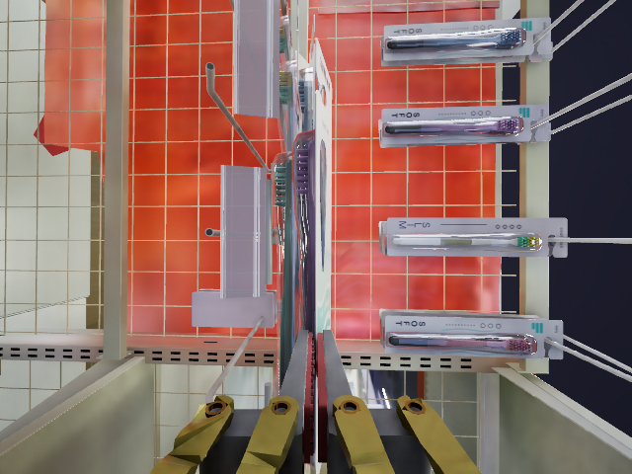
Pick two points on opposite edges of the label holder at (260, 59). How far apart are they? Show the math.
Real size ≈ 2.5 cm
Opposite edges: (234, 59), (279, 59)
Size in pixels = 279 − 234 = 45 px
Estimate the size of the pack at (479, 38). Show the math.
Real size ≈ 21.0 cm
Opposite edges: (384, 43), (533, 36)
Size in pixels = √((533 − 384)² + (43 − 36)²) = 149 px
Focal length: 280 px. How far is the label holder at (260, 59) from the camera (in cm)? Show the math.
Depth = focal length × real size ÷ size in pixels = 280 × 2.5 ÷ 45 = 15.6 cm
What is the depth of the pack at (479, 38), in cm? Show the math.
Depth = focal length × real size ÷ size in pixels = 280 × 21.0 ÷ 149 = 39.5 cm
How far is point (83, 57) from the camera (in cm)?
56.8
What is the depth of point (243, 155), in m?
0.555
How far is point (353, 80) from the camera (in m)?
0.545
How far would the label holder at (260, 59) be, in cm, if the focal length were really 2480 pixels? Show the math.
Depth = focal length × real size ÷ size in pixels = 2480 × 2.5 ÷ 45 = 137.8 cm
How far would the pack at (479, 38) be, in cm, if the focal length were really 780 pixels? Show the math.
Depth = focal length × real size ÷ size in pixels = 780 × 21.0 ÷ 149 = 109.9 cm
